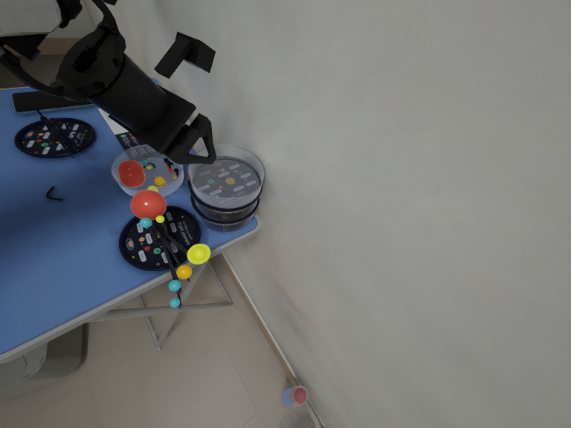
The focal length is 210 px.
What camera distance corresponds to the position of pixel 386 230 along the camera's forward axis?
0.22 metres

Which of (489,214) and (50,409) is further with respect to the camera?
(50,409)

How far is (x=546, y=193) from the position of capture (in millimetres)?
124

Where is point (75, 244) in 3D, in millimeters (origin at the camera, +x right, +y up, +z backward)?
(-334, -49, -341)

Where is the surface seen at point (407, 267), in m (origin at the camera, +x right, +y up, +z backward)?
(0.126, -0.055, -0.222)

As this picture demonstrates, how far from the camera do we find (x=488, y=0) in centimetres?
11.4

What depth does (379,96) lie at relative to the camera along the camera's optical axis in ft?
0.58

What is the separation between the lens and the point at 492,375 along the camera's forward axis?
0.19 m

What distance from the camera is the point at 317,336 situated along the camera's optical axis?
0.49 m

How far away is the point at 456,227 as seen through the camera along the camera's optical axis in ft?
0.56

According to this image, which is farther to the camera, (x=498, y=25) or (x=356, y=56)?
(x=356, y=56)

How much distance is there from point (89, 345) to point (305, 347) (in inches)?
34.44

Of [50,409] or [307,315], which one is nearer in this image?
[307,315]

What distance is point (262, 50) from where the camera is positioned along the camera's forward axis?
0.882ft

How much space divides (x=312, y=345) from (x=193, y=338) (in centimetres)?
63.4

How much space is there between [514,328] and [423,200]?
11.7 cm

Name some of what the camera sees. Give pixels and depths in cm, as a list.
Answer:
- red planet ball (128, 178): 39.4 cm
- clear round container (213, 191): 36.0 cm
- solar system model (160, 232): 34.5 cm
- round transparent container (229, 226): 38.7 cm

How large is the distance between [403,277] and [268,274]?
1.419 feet
